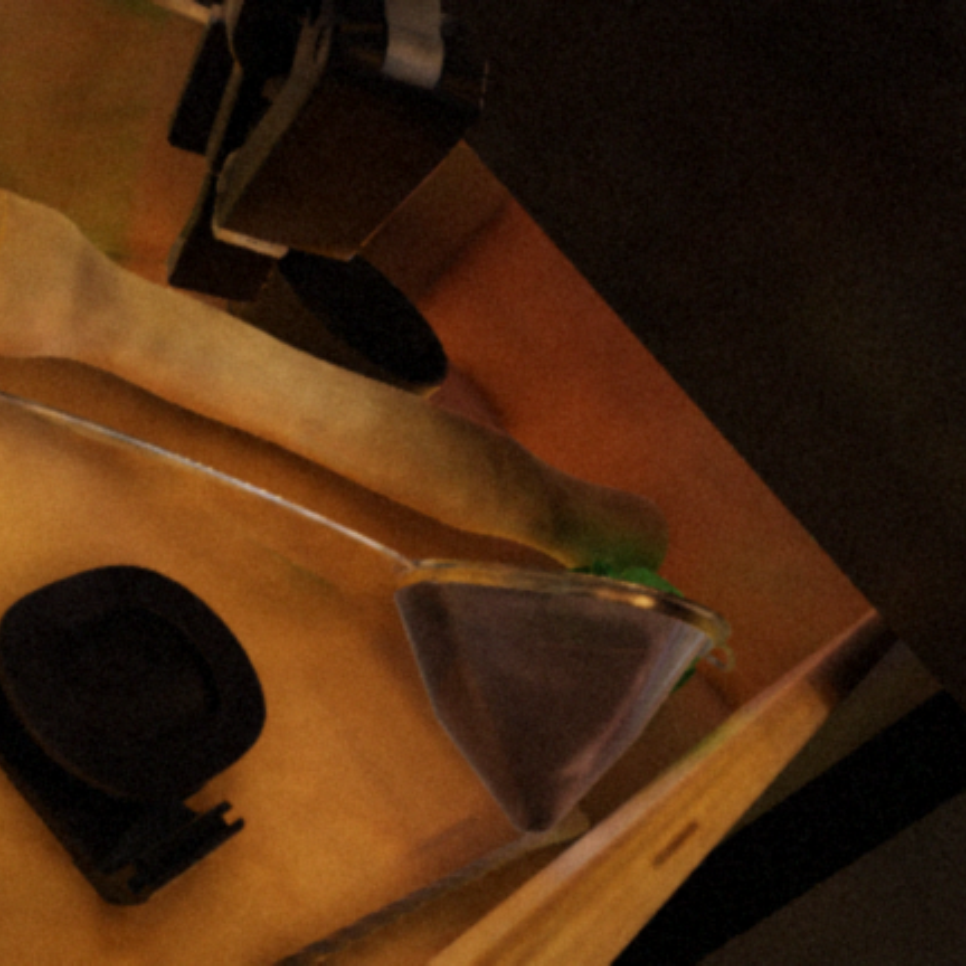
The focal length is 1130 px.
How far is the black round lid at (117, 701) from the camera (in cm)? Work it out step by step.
Actual size ≈ 6.3 cm
Endpoints: (31, 591), (226, 842)
Apparent size = √((226 - 31)² + (842 - 591)²) = 318 px
Depth = focal length × actual size / apparent size = 1130 × 6.3 / 318 = 22.4 cm
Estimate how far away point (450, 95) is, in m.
0.171
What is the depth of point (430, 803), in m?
0.294
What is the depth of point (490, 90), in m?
0.312
